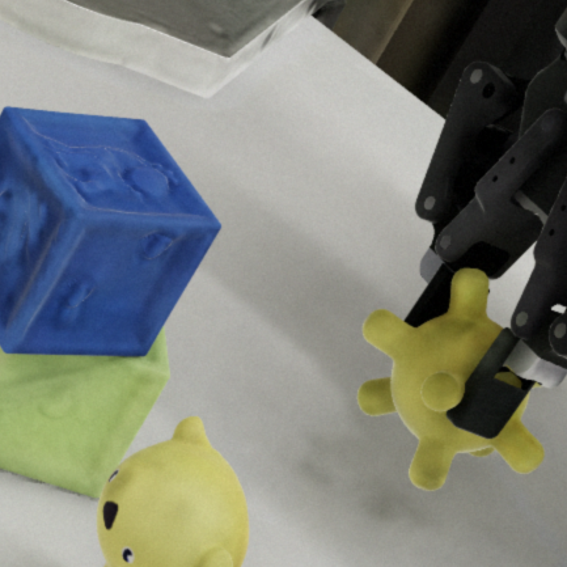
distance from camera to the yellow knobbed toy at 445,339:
827mm
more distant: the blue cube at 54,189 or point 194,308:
point 194,308
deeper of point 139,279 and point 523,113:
point 523,113
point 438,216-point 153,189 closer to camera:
point 153,189
